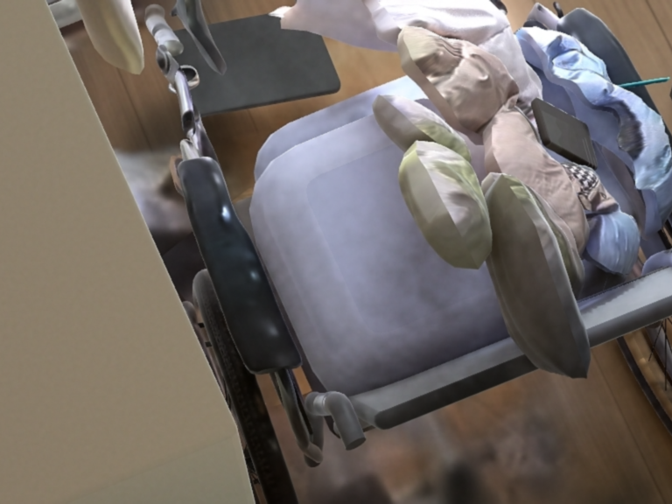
Input: depth from camera for the phone at (562, 136)
Output: approximately 2.35 m
Input: What's the depth of the spot at (624, 324) in this frame?
Output: approximately 2.16 m
Input: depth from camera for the beige puffy jacket at (451, 71)
Output: approximately 2.25 m
Input: The blue jacket at (628, 115) is how far from the camera?
Output: approximately 2.40 m
Input: the depth at the spot at (590, 208)?
Output: approximately 2.30 m
Input: Roughly how far is the phone at (562, 136) from the blue jacket at (628, 115) in the actual scene?
Output: approximately 0.10 m
Input: Does the spot at (623, 246) fall at a range of less than 1.2 m from the camera? Yes or no?
Output: no
